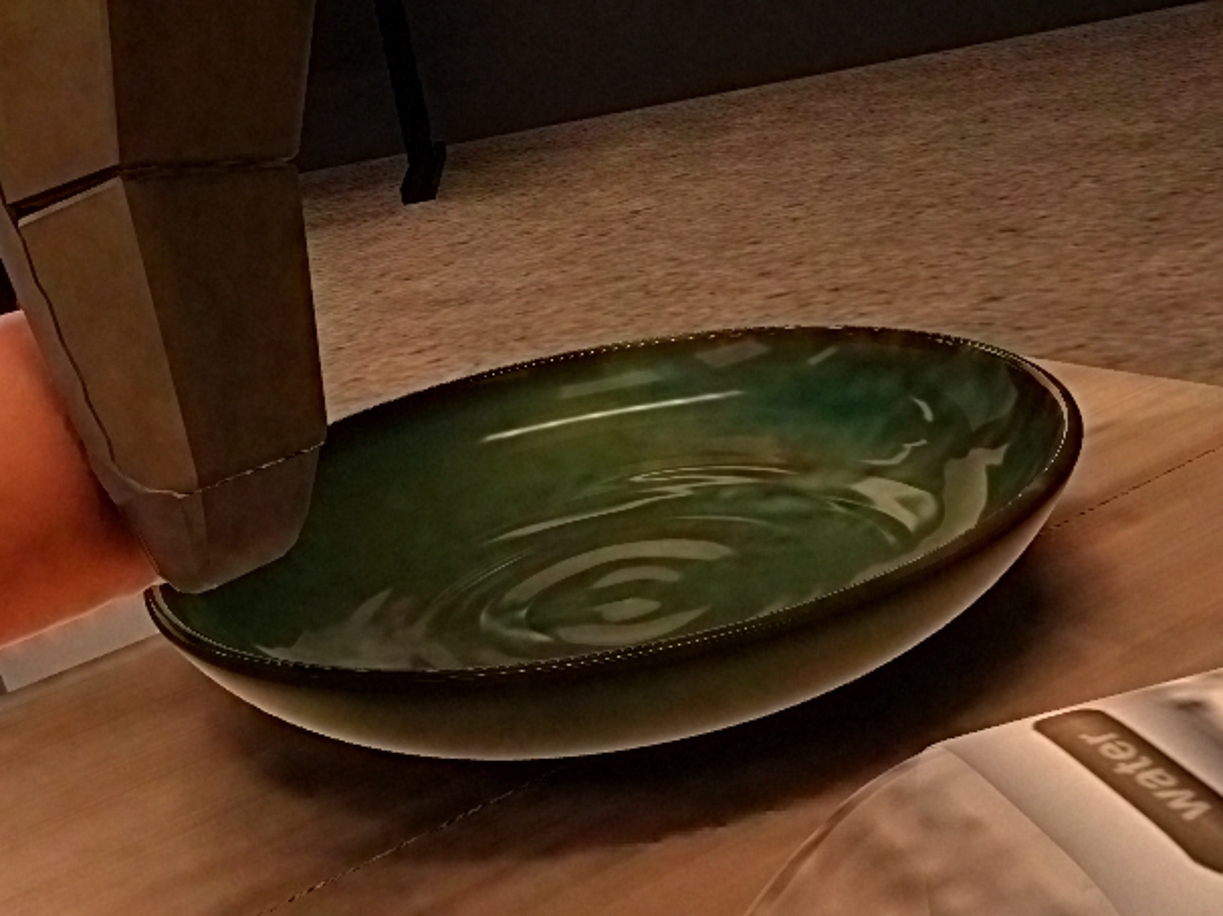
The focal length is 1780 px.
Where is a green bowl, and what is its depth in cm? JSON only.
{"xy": [592, 559], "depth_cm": 42.0}
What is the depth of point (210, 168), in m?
0.211
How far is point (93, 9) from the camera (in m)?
0.190
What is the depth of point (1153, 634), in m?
0.352
